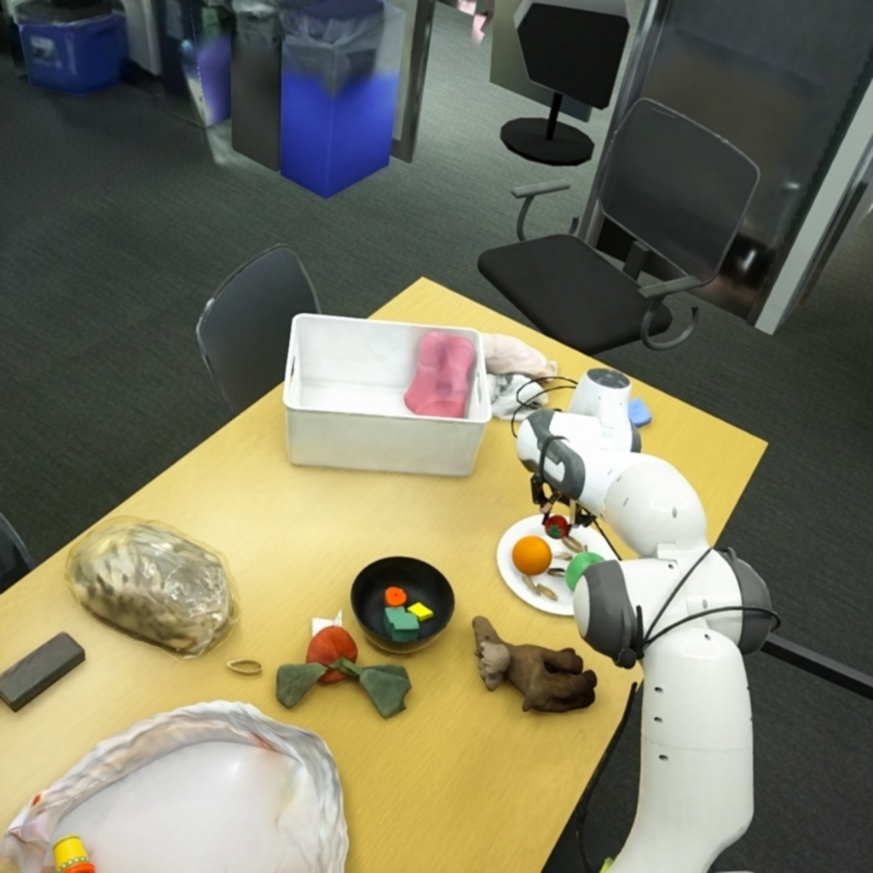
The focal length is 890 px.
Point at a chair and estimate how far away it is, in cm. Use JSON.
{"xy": [661, 167], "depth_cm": 291.4}
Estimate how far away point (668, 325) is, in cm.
283.9
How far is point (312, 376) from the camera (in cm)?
188.1
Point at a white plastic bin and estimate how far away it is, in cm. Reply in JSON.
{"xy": [362, 365], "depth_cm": 187.2}
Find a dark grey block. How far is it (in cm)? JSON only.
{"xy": [50, 662], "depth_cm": 131.7}
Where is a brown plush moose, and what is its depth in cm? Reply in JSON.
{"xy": [549, 690], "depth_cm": 138.4}
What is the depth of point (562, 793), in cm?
131.4
